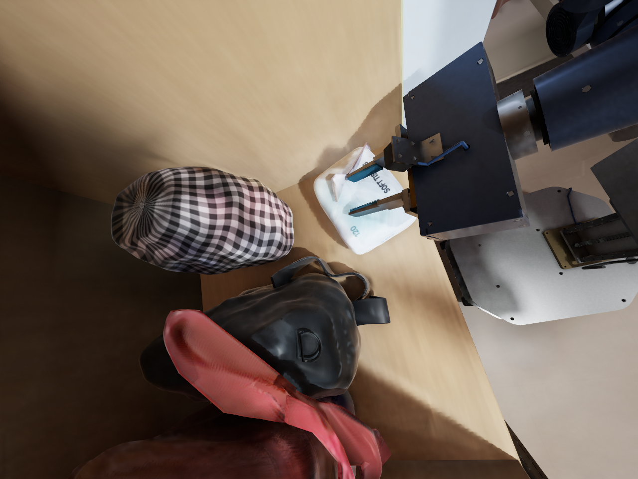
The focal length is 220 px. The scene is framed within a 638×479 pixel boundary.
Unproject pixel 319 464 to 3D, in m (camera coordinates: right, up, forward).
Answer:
(0.001, -0.193, 0.186)

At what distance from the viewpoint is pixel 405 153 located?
8.11 inches

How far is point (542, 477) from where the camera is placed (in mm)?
439

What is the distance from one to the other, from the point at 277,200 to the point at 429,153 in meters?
0.230

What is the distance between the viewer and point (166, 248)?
0.875ft

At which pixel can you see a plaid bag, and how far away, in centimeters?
[190, 233], 25.8 centimeters

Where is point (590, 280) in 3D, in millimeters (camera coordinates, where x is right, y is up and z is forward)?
(1088, -162, 868)

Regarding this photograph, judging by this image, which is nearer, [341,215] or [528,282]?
[341,215]

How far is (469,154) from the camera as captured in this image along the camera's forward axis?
0.605ft

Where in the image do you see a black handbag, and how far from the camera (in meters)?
(322, 312), 0.219 meters

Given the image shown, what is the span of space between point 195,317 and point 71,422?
0.822 ft

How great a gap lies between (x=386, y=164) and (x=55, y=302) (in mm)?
427

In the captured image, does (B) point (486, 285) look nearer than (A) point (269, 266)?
No

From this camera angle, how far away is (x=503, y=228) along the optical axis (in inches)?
7.36

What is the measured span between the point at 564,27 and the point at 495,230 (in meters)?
0.530

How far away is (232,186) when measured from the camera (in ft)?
0.964

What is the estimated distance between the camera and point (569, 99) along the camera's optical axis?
0.140 metres

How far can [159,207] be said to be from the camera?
0.250 meters
